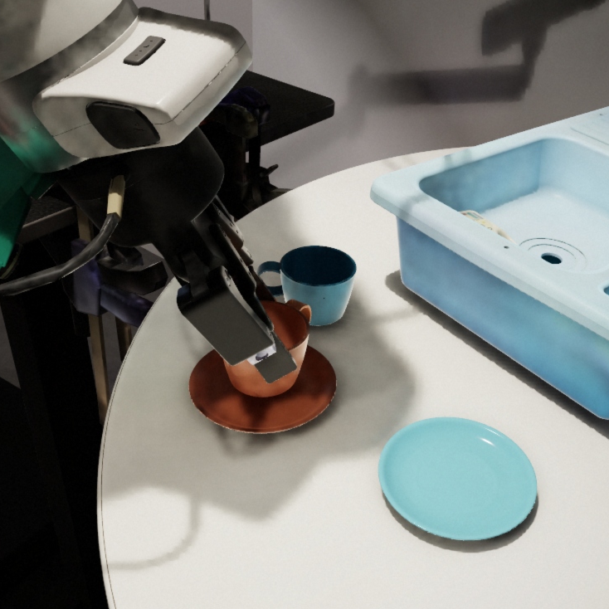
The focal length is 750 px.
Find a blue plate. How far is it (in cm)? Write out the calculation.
Position in the image: (494, 497)
Opposite edges: (379, 478), (535, 478)
Apparent size = 535 − 379 = 156 px
True size ≈ 9.7 cm
Distance = focal length × true size / apparent size = 750 × 9.7 / 156 = 46.6 cm
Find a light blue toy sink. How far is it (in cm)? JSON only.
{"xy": [602, 218], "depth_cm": 69.6}
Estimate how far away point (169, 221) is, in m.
0.38
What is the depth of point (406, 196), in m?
0.56
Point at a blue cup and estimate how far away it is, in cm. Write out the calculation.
Position in the image: (318, 265)
Opposite edges: (284, 254), (347, 304)
Apparent size = √((347 − 284)² + (304 − 254)²) = 80 px
True size ≈ 6.2 cm
Distance = focal length × true size / apparent size = 750 × 6.2 / 80 = 58.1 cm
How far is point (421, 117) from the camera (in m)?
1.66
